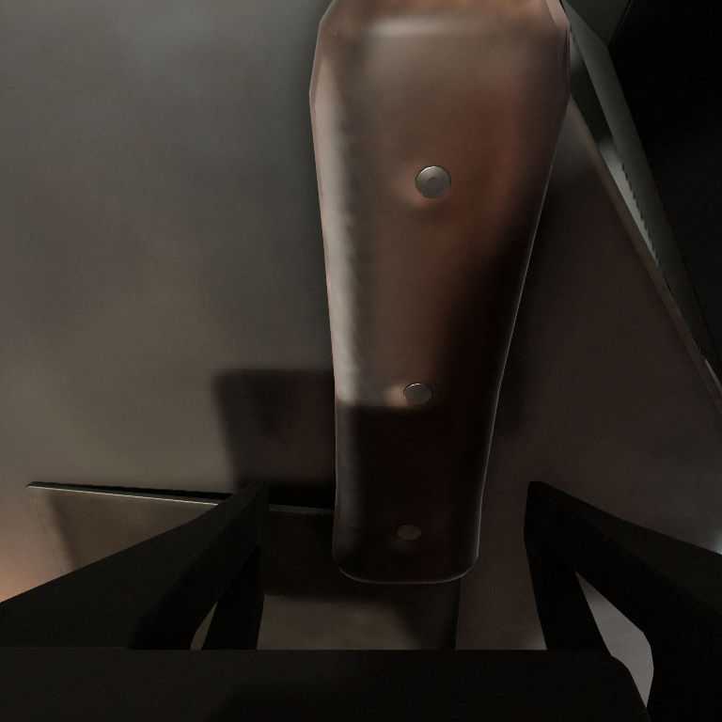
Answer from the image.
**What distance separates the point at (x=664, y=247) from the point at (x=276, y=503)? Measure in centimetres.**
About 79.8 centimetres.

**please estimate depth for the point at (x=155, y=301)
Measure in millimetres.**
About 137 millimetres.

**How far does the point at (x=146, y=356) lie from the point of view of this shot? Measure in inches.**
About 5.7 inches.

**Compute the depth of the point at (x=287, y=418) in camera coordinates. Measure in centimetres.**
About 15.6 centimetres.

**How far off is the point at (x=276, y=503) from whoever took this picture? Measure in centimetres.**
About 17.4 centimetres.

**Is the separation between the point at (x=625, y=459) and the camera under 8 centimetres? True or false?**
False.

